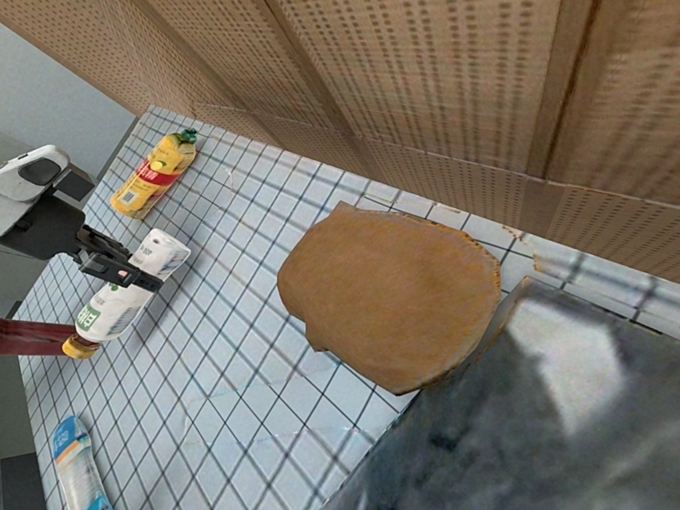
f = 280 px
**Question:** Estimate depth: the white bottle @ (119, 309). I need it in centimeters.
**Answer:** 40.7

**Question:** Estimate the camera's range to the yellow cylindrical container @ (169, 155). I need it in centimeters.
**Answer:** 56.3

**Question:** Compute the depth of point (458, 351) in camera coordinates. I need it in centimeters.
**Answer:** 23.0

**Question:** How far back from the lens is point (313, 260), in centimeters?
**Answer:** 28.1

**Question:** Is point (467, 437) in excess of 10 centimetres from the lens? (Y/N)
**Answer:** Y

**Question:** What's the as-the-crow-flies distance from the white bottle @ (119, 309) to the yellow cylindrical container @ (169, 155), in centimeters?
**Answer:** 31.9

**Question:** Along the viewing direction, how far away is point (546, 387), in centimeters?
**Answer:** 20.9

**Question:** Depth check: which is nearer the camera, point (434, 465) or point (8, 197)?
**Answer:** point (434, 465)

